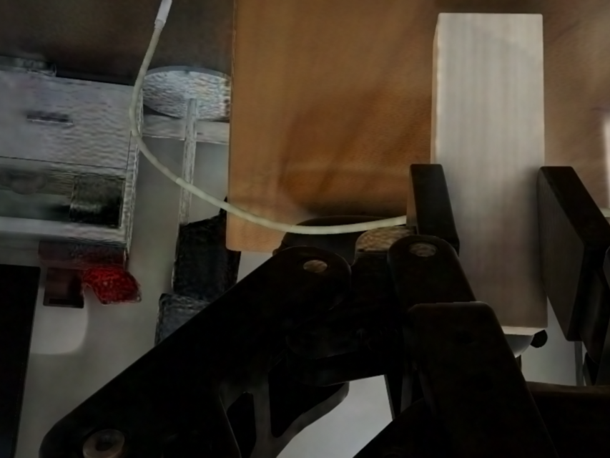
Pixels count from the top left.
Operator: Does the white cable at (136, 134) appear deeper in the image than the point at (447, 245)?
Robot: Yes
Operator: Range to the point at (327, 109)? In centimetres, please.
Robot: Close to 24.8 centimetres.
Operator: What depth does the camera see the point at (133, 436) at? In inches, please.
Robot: 3.4 inches, roughly.
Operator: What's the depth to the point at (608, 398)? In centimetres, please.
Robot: Somewhere near 9.5 centimetres.
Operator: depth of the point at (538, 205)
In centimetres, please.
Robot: Around 16.2 centimetres.
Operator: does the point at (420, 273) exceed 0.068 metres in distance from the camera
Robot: Yes
